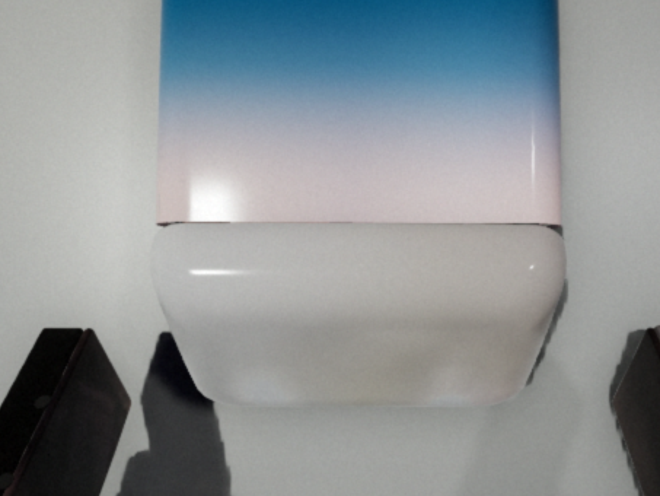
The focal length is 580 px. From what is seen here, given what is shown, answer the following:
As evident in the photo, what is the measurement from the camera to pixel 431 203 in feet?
0.25

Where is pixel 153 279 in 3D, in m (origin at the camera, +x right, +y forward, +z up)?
(-0.023, 0.080, -0.004)

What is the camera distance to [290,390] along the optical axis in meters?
0.09

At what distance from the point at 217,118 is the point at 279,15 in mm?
16

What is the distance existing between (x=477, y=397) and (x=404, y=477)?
0.107 feet

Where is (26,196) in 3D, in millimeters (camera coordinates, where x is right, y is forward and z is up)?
(-60, 122, 10)

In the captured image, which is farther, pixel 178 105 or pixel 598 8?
pixel 598 8

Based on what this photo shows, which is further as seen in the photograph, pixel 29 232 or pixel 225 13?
pixel 29 232

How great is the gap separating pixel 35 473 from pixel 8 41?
0.09 metres

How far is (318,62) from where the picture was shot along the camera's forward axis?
0.08m

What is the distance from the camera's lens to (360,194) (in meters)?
0.08

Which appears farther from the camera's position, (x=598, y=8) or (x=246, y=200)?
(x=598, y=8)

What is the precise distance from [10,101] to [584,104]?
11.6cm

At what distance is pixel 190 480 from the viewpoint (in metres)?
0.12

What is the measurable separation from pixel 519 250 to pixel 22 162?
0.10 m

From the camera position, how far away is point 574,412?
11.2cm

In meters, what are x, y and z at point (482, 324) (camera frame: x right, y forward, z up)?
(0.020, 0.076, -0.010)

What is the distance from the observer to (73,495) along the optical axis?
8.6cm

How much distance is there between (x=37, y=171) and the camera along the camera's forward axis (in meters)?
0.12

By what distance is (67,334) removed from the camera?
9.1cm

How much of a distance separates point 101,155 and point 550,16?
0.291 feet
